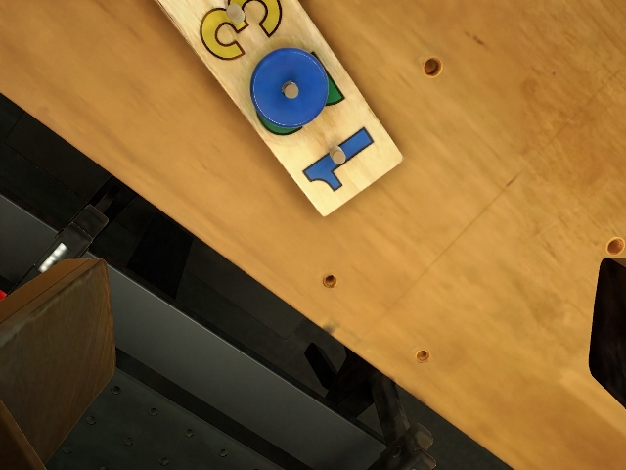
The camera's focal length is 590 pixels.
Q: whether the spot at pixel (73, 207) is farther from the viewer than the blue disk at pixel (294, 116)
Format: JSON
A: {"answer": true}
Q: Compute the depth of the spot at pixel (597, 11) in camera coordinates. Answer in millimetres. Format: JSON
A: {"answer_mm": 306}
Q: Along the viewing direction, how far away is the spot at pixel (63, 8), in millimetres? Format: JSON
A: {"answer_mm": 283}
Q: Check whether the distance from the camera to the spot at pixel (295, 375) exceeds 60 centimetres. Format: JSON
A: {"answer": true}
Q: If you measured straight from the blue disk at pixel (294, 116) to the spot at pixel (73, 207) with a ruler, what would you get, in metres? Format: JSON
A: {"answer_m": 0.929}
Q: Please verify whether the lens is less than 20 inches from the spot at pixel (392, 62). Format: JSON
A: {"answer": true}
